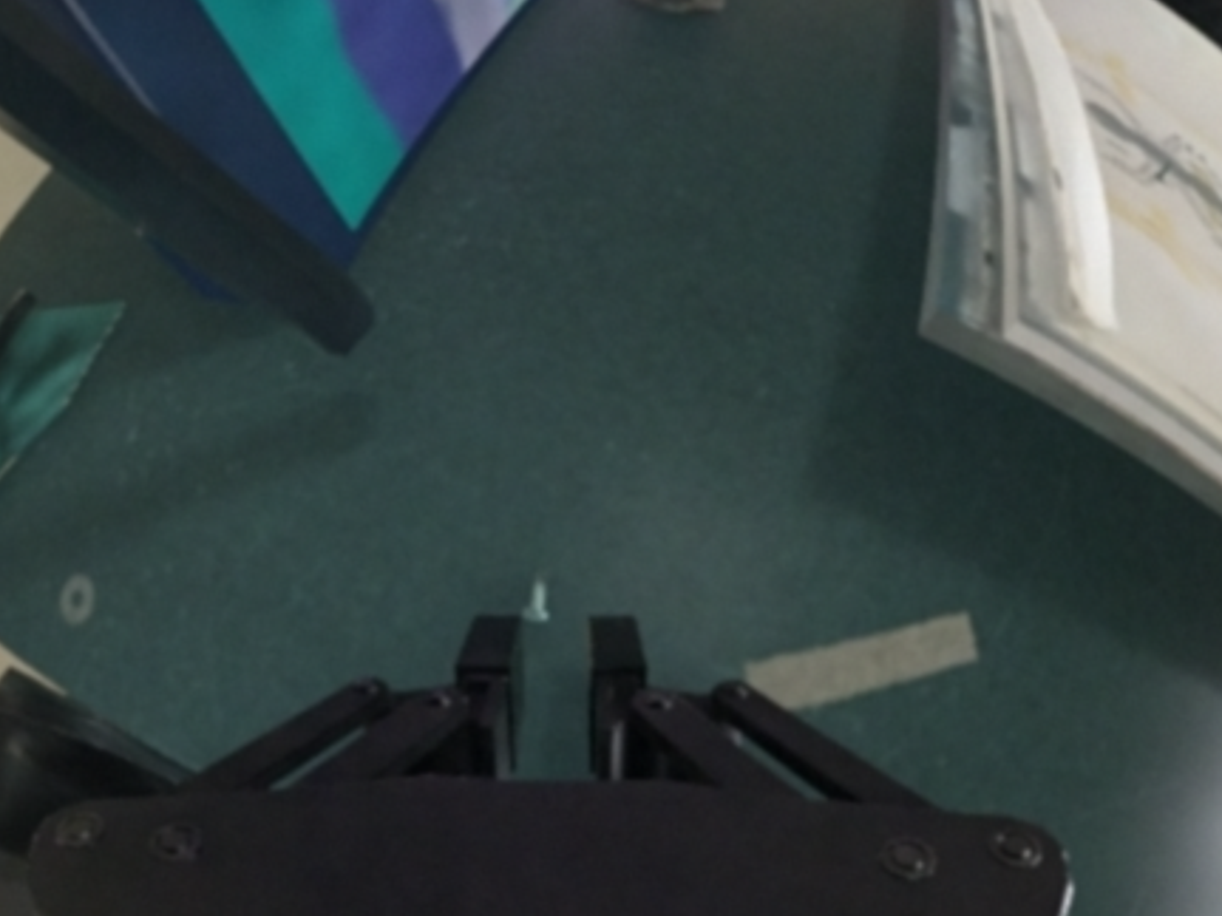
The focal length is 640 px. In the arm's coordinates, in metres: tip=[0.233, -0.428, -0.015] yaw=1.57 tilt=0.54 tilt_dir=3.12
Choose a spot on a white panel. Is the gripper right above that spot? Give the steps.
White panel: pixel (1044, 216)
Where the gripper would land: (557, 669)
Gap right in the picture: about 0.100 m
Gap up in the picture: about 0.077 m
Picture right, in the arm's axes = (cos(yaw), sin(yaw)) = (cos(1.57), sin(1.57)) = (0.001, 1.000)
Picture up, in the arm's axes = (-sin(yaw), cos(yaw)) = (-1.000, 0.001)
Move = gap right * picture right + gap up * picture up = 0.100 * (0.001, 1.000) + 0.077 * (-1.000, 0.001) = (-0.077, 0.100) m
New position = tip + move = (0.233, -0.428) + (-0.077, 0.100) = (0.156, -0.328) m
Distance to move = sqrt((-0.077)^2 + 0.100^2) = 0.126 m
Lined up (within 0.02 m)? 0.126 >= 0.02, so no
